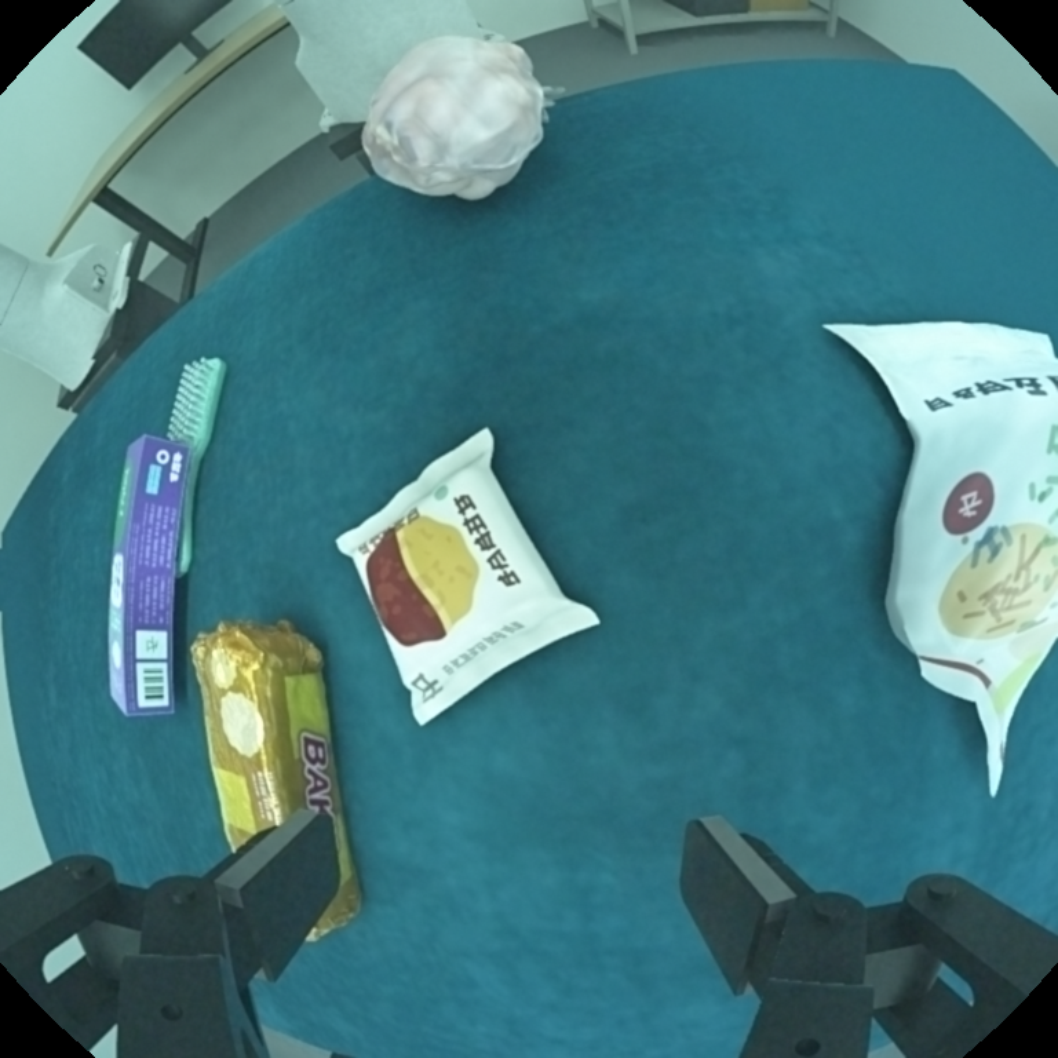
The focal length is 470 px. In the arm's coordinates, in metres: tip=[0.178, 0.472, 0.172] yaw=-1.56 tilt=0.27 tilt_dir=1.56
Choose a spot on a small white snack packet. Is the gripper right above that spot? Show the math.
Small white snack packet: pixel (445, 531)
Where the gripper would land: (583, 735)
Error right in the image ≈ -0.052 m
Error up in the image ≈ 0.087 m
Image right, in the arm's axes = (cos(yaw), sin(yaw)) = (cos(-1.56), sin(-1.56)) = (0.011, -1.000)
Image up, in the arm's axes = (-sin(yaw), cos(yaw)) = (1.000, 0.011)
Move = error right × image right + error up × image up = -0.052 × (0.011, -1.000) + 0.087 × (1.000, 0.011) = (0.086, 0.053) m
Goal = tip + move = (0.178, 0.472) + (0.086, 0.053) = (0.264, 0.525) m
Distance to move = √(0.086² + 0.053²) = 0.101 m
Lined up (within 0.02 m)? 0.101 ≥ 0.02, so no
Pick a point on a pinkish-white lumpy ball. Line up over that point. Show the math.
Pinkish-white lumpy ball: pixel (478, 116)
Where the gripper would land: (583, 735)
Error right in the image ≈ -0.029 m
Error up in the image ≈ 0.285 m
Image right, in the arm's axes = (cos(yaw), sin(yaw)) = (cos(-1.56), sin(-1.56)) = (0.011, -1.000)
Image up, in the arm's axes = (-sin(yaw), cos(yaw)) = (1.000, 0.011)
Move = error right × image right + error up × image up = -0.029 × (0.011, -1.000) + 0.285 × (1.000, 0.011) = (0.285, 0.032) m
Goal = tip + move = (0.178, 0.472) + (0.285, 0.032) = (0.463, 0.504) m
Distance to move = √(0.285² + 0.032²) = 0.287 m
Already lined up (within 0.02 m)? 0.287 ≥ 0.02, so no
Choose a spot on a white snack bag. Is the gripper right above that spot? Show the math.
White snack bag: pixel (992, 440)
Where the gripper would land: (583, 735)
Error right in the image ≈ 0.173 m
Error up in the image ≈ 0.109 m
Image right, in the arm's axes = (cos(yaw), sin(yaw)) = (cos(-1.56), sin(-1.56)) = (0.011, -1.000)
Image up, in the arm's axes = (-sin(yaw), cos(yaw)) = (1.000, 0.011)
Move = error right × image right + error up × image up = 0.173 × (0.011, -1.000) + 0.109 × (1.000, 0.011) = (0.111, -0.172) m
Goal = tip + move = (0.178, 0.472) + (0.111, -0.172) = (0.289, 0.300) m
Distance to move = √(0.111² + (-0.172)²) = 0.205 m
Lined up (within 0.02 m)? 0.205 ≥ 0.02, so no
